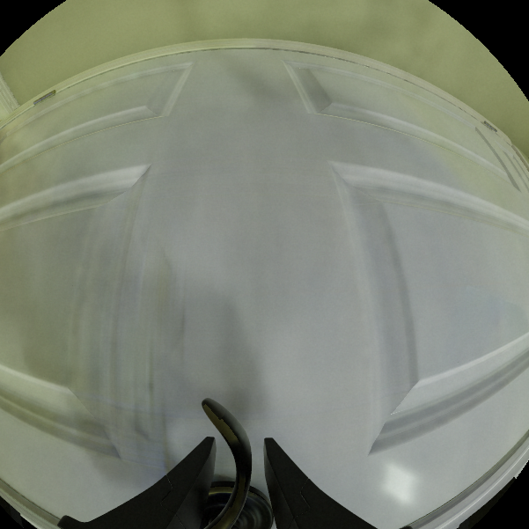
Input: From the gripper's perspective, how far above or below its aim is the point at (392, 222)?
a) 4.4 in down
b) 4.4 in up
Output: b
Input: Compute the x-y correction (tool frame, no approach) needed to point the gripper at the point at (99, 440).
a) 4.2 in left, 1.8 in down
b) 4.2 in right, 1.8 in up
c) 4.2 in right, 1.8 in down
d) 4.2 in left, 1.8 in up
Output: a
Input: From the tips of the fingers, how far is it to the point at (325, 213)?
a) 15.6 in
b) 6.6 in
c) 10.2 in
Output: b
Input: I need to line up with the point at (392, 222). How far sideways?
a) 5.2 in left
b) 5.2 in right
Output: b
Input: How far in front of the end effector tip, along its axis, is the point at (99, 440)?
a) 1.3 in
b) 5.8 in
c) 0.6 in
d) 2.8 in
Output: c
